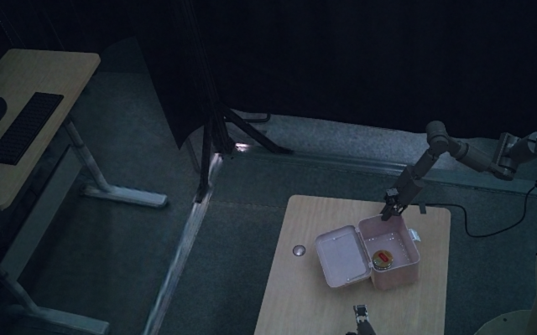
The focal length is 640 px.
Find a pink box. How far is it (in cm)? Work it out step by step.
Pixel: (357, 249)
Edge pixels: (361, 219), (380, 290)
Apparent size = sqrt((380 - 361)**2 + (290 - 219)**2) = 73 px
Physical size ~ 24.7 cm
Distance = focal length * physical size / apparent size = 640 * 24.7 / 73 = 216.5 cm
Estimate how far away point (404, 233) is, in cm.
219.0
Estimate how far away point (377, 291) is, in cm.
213.7
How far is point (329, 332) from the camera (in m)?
2.06
